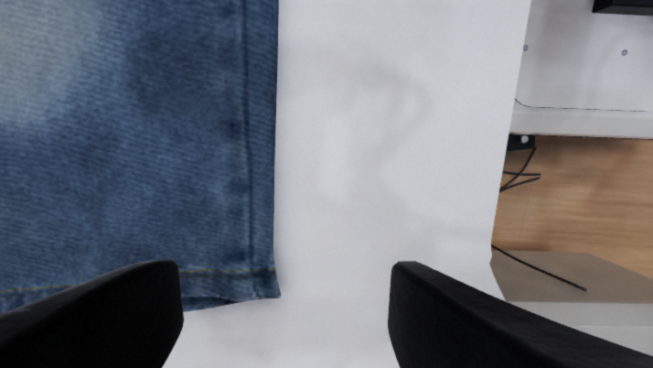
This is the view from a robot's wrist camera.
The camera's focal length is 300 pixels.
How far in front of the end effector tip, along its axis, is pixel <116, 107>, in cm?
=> Around 5.3 cm to go.
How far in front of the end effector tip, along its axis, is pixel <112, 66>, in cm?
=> Around 5.4 cm to go.
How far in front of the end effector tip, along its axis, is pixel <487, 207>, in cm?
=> Around 6.3 cm to go.
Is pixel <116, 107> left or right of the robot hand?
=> Left, I think.
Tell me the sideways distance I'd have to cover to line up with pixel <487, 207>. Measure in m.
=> Probably 0.093 m to the right.
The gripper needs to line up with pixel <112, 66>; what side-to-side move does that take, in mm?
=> That's 72 mm to the left.
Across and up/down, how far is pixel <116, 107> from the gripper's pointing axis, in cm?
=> Go 7.2 cm to the left and 5.2 cm up.
